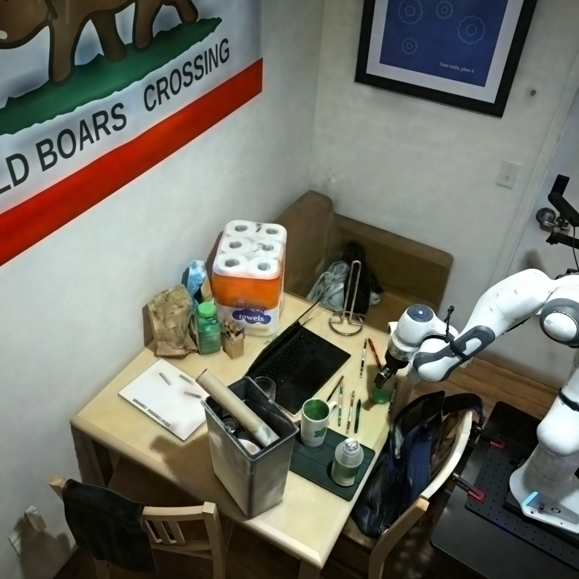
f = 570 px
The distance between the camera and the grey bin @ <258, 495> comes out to 1.5 m.
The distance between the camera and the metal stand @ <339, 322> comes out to 2.2 m.
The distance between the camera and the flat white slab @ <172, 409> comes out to 1.9 m.
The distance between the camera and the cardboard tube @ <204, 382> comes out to 1.4 m.
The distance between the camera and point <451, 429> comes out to 2.0 m.
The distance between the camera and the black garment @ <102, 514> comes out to 1.5 m.
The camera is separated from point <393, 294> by 2.8 m.
